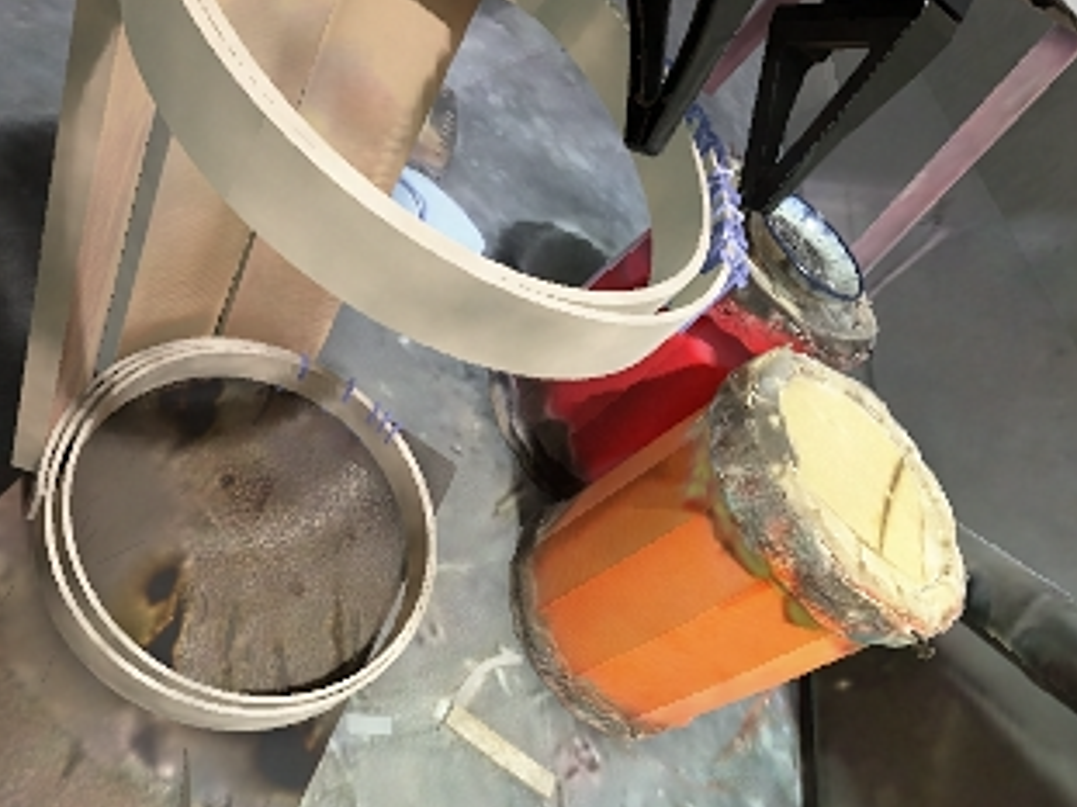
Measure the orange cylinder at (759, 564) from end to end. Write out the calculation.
True span ≈ 28.6 cm
Endpoints: (562, 706), (917, 452)
Span in pixels = √((917 − 562)² + (706 − 452)²) = 437 px
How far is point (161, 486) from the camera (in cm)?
37.4
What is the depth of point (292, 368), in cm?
42.6
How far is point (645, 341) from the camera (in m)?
0.191
